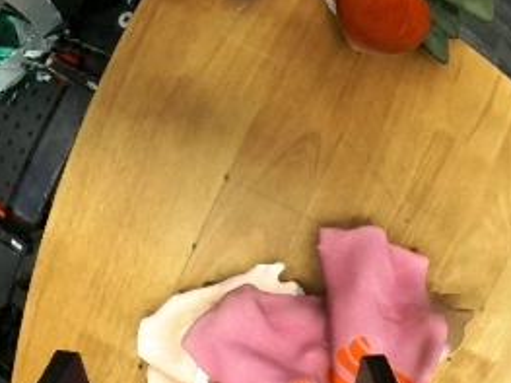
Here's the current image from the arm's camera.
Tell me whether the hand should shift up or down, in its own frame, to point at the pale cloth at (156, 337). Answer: You'd move down.
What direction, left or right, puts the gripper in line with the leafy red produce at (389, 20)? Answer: Confirmed: right.
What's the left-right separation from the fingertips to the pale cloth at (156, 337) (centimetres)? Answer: Roughly 7.2 cm left.
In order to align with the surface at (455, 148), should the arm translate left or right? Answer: Pretty sure it's right.
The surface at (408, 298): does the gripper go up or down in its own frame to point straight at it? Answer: You'd move down.
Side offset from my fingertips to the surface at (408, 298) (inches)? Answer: Roughly 5.9 in right for the surface at (408, 298).
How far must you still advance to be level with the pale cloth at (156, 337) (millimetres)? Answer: Approx. 166 mm.
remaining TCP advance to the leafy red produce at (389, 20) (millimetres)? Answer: 167 mm from the fingertips.
